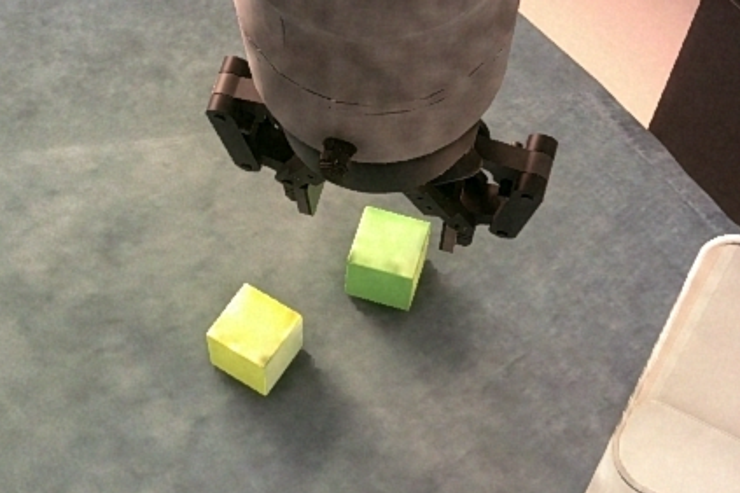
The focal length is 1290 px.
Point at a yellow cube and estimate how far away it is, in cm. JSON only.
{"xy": [258, 340], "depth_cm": 62.7}
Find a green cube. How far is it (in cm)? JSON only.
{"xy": [383, 233], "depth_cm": 65.5}
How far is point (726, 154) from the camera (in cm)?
96.0
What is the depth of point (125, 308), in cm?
67.2
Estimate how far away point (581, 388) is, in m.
0.657
